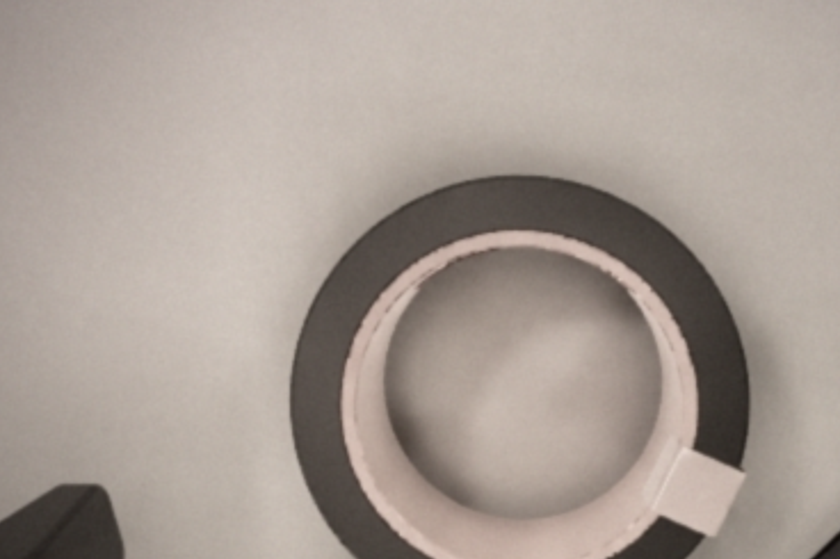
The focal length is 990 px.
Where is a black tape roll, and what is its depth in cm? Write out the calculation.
Position in the image: (425, 231)
Opposite edges: (289, 401), (750, 401)
Size in the image = 750 - 289 = 461 px
Real size: about 5.4 cm
Distance from the camera = focal length * real size / size in the image = 990 * 5.4 / 461 = 11.6 cm
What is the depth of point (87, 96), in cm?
13.0
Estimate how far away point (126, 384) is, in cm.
13.6
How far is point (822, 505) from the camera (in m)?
0.14
